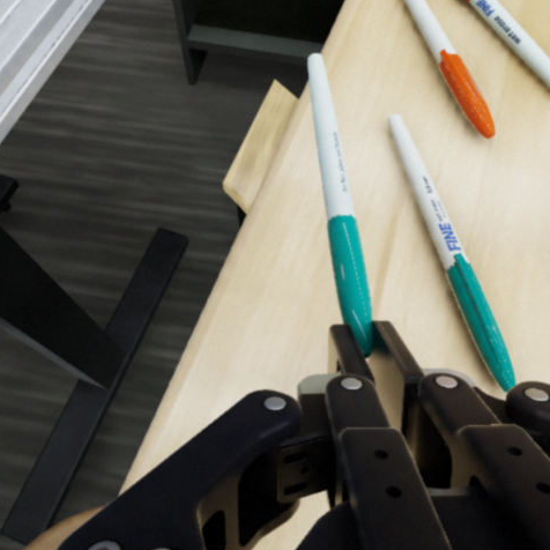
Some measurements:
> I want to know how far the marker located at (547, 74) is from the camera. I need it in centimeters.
That's 26.5 cm.
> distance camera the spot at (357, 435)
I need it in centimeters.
Around 9.7 cm.
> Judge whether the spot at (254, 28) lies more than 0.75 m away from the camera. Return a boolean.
True
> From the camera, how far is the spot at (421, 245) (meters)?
Around 0.233 m.
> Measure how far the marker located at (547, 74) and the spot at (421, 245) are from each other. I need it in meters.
Roughly 0.122 m.
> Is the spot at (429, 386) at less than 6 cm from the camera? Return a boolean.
False
